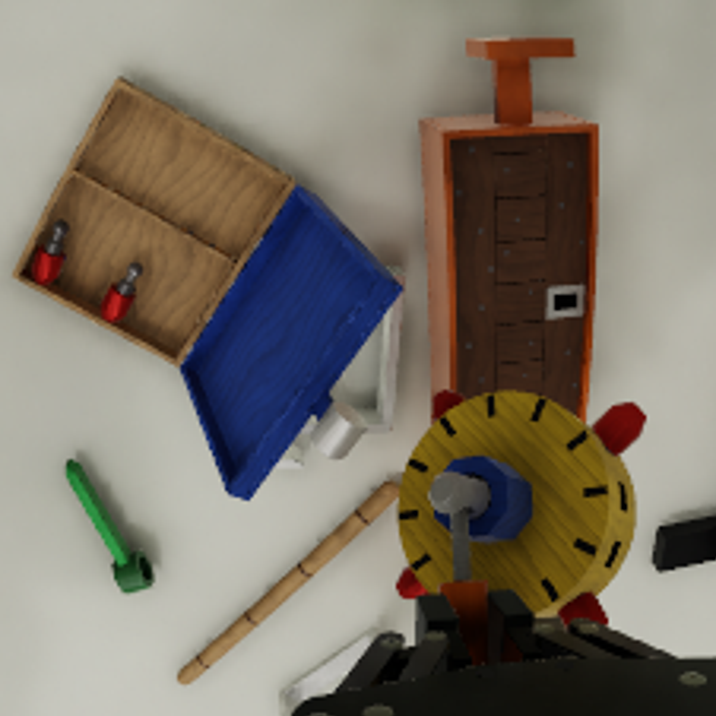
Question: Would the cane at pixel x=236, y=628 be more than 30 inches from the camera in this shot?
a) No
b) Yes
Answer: a)

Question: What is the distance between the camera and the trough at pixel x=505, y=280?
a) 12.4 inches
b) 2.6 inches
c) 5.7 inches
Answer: a)

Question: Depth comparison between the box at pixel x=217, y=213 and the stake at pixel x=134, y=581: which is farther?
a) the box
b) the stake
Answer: b)

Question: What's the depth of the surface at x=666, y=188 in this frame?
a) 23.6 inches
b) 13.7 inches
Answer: b)

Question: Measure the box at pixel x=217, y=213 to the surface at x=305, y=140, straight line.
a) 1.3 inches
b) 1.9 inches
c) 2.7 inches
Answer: b)

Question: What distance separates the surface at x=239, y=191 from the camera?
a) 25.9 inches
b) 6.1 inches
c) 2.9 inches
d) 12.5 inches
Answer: d)

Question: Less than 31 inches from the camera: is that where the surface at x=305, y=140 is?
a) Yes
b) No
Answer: a)

